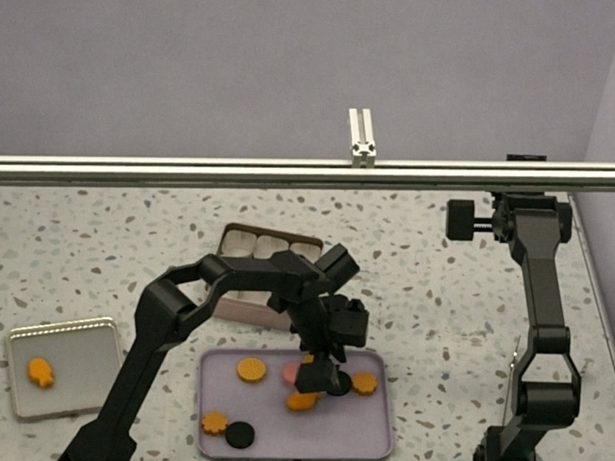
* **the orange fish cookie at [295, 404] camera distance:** 2.3m.
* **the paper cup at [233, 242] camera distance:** 2.5m.
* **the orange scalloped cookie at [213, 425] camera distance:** 2.2m.
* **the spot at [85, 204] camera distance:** 2.6m.
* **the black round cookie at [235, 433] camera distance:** 2.2m.
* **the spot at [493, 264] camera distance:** 2.5m.
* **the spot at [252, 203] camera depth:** 2.6m.
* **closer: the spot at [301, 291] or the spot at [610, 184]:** The spot at [610, 184].
